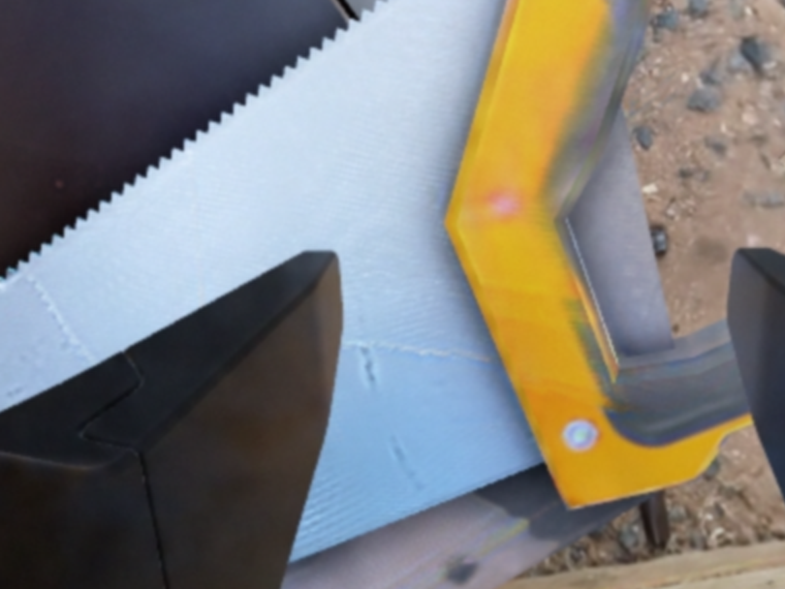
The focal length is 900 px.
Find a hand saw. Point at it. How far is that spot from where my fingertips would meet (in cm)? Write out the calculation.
Where the fingertips would meet: pixel (535, 290), depth ≈ 11.2 cm
Hand saw: pixel (459, 344), depth ≈ 21.9 cm
Forward = object depth - fingertip depth = 21.9 - 11.2 = 10.7 cm
Right of the fingertips ≈ -1.5 cm
Down from the fingertips ≈ 2.3 cm
Straight-line distance = √(forward² + right² + down²) = √(10.7² + (-1.5)² + 2.3²) = 11.0 cm
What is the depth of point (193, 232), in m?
0.217
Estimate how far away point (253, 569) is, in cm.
8.0
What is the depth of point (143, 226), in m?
0.217
